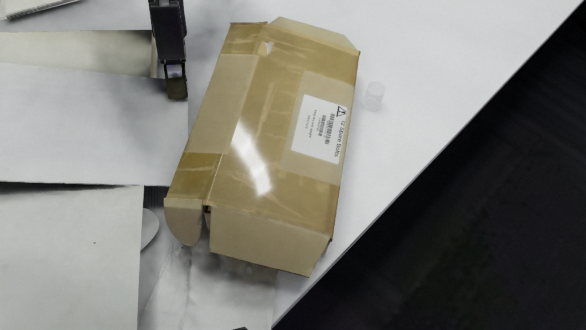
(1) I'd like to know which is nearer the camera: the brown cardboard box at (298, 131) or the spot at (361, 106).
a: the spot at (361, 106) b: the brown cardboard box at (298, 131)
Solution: b
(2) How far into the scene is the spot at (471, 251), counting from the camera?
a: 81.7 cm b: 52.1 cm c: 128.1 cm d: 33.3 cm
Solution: c
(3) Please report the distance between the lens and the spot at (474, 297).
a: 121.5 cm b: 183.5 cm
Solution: a
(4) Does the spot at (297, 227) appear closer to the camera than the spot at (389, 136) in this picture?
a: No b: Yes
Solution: b
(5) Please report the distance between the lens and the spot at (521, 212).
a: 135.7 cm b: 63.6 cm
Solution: a
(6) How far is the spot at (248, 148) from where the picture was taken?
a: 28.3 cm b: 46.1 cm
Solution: b
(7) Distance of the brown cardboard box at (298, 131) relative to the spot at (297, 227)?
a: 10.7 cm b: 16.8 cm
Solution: a
